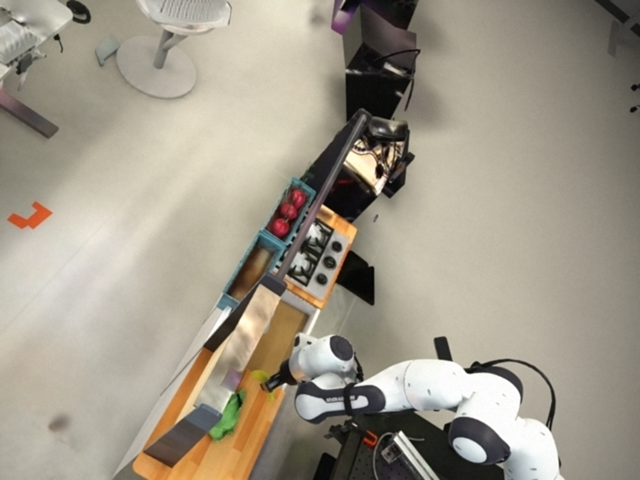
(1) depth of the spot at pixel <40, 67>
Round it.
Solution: 2.6 metres
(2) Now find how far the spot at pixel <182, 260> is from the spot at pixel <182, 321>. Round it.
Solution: 0.3 metres
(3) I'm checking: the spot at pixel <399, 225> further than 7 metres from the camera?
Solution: no
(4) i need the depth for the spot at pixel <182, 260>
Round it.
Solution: 2.5 metres
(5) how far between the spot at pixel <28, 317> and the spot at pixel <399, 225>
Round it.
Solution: 1.9 metres
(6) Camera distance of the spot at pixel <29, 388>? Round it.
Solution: 2.0 metres
